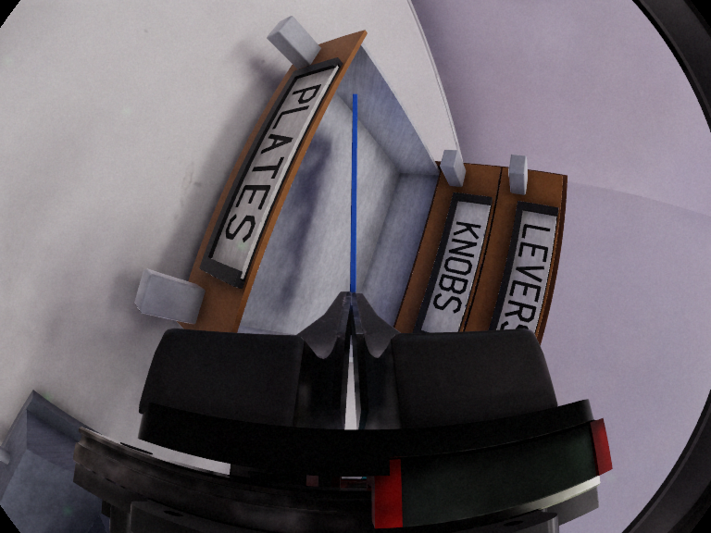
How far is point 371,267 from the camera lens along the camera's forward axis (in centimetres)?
30.0

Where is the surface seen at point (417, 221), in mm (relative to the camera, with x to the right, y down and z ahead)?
(62, -45, 288)

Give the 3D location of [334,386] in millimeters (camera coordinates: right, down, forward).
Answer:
(-6, 33, 76)

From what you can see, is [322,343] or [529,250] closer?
[322,343]

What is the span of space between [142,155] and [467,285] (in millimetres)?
249

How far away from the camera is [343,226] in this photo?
25.6 centimetres

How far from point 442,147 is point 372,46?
0.25m

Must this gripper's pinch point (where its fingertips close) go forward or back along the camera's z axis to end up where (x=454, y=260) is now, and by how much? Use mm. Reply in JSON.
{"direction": "forward", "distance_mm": 96}

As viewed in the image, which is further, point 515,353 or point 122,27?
point 122,27

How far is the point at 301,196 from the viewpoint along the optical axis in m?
0.21

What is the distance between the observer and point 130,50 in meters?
0.10

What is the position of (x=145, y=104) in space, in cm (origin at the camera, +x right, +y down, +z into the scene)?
(-12.3, -9.5, 12.4)

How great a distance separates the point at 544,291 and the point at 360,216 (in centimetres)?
17.4

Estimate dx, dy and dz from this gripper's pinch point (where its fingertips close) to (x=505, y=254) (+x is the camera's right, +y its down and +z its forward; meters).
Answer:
(0.124, -0.022, 0.077)

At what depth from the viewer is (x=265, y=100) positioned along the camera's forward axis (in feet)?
0.63

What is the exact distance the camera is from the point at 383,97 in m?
0.20

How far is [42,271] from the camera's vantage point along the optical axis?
0.09 m

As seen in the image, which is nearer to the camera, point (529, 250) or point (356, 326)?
point (356, 326)

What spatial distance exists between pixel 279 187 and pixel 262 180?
13 mm

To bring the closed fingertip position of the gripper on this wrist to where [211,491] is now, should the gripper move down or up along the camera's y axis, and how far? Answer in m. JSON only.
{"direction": "down", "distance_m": 0.017}

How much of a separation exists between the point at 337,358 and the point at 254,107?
0.19 m

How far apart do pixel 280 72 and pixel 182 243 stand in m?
0.15

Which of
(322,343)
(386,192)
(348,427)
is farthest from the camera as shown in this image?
(348,427)

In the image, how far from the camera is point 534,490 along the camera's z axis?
22 millimetres

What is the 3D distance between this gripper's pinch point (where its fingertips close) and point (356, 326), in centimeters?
4.7

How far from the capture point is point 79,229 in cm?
11.0

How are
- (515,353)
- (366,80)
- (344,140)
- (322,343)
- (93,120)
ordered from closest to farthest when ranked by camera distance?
(515,353)
(322,343)
(93,120)
(366,80)
(344,140)
